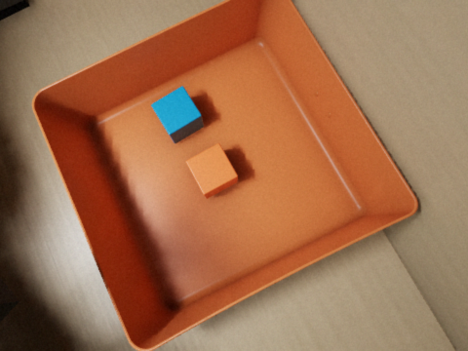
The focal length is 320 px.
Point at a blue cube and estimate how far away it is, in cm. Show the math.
Pixel: (177, 117)
Edges: (167, 94), (190, 134)
Size in pixels = sqrt((190 - 167)**2 + (134 - 94)**2) = 46 px
Real size ~ 3.8 cm
Depth = focal length * real size / size in pixels = 320 * 3.8 / 46 = 26.4 cm
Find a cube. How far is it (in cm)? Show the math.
Pixel: (220, 174)
Edges: (195, 180), (229, 161)
Size in pixels = sqrt((229 - 195)**2 + (180 - 161)**2) = 39 px
Real size ~ 2.9 cm
Depth = focal length * real size / size in pixels = 320 * 2.9 / 39 = 23.8 cm
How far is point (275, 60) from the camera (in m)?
0.28
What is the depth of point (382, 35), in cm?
15.6
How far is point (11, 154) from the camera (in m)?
0.29
